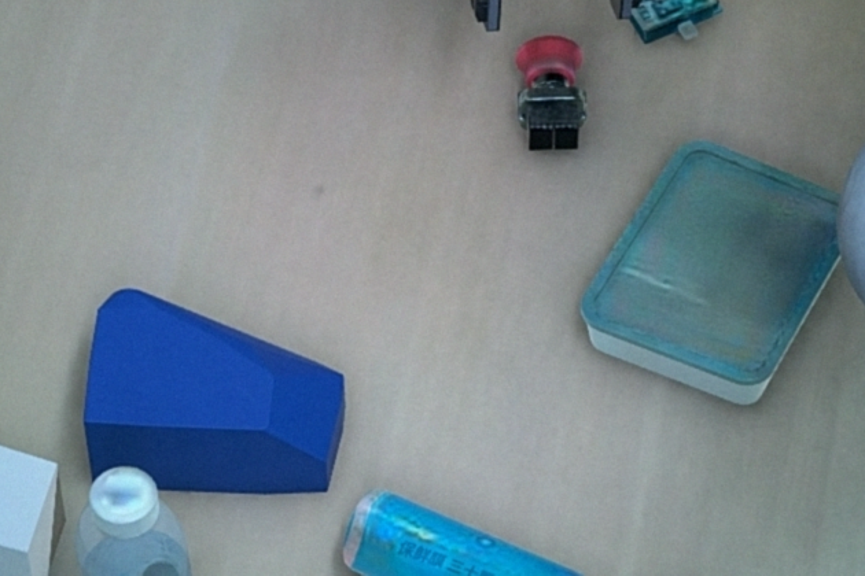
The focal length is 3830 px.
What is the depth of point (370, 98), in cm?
223.5
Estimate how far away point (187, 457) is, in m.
2.041
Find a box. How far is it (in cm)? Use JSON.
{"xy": [677, 368], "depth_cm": 209.0}
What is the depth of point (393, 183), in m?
2.196
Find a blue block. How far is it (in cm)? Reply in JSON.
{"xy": [203, 428], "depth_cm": 201.8}
